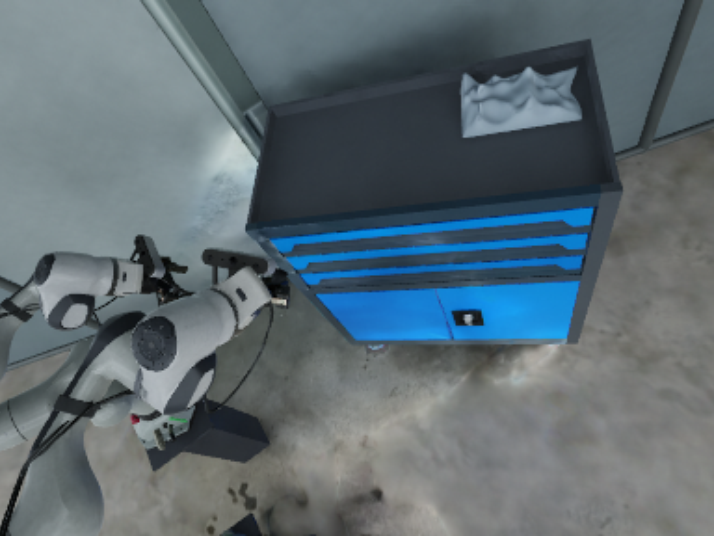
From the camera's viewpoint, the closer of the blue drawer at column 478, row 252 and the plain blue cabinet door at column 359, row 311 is the blue drawer.
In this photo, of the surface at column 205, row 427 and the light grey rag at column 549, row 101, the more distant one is the surface at column 205, row 427.
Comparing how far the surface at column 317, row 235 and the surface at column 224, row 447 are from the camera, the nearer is the surface at column 317, row 235.
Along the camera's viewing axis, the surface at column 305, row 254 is 4.0 ft out.
